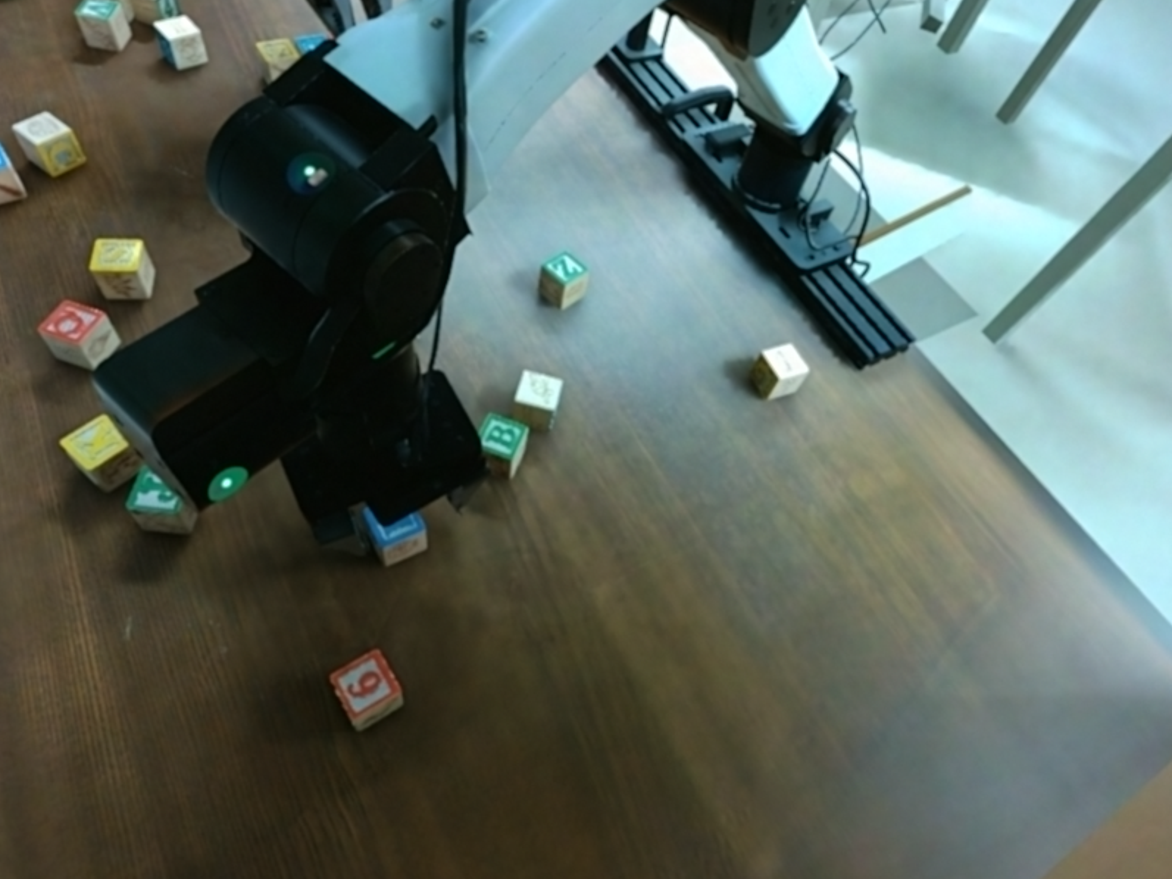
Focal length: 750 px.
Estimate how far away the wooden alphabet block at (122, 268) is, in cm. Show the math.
True span ~ 4.4 cm
Opposite edges: (91, 268), (154, 268)
Span in pixels = 154 - 91 = 63 px
Distance from the camera = focal length * true span / span in pixels = 750 * 4.4 / 63 = 52.4 cm
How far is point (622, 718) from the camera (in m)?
0.466
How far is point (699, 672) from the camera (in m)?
0.490
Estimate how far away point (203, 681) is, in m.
0.435
